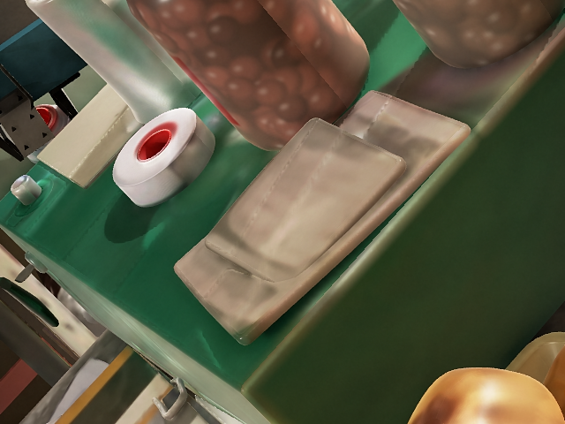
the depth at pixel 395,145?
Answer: That's 78.9 centimetres.
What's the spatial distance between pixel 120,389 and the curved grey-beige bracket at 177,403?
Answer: It's about 7.2 centimetres.
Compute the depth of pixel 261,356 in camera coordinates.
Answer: Roughly 74.0 centimetres.
